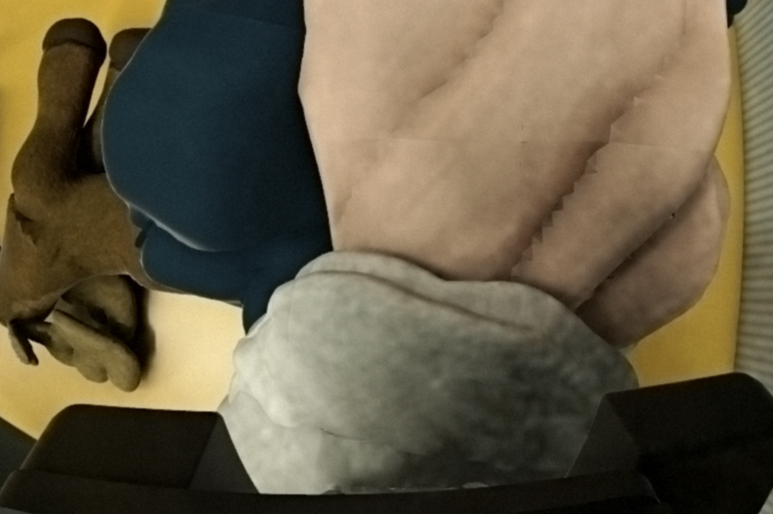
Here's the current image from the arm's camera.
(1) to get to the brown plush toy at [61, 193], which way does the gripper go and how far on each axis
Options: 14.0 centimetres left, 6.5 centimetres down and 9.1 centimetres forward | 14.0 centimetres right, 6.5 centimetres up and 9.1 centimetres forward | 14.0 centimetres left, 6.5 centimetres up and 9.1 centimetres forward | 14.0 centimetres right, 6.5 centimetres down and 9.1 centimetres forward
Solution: 14.0 centimetres left, 6.5 centimetres up and 9.1 centimetres forward
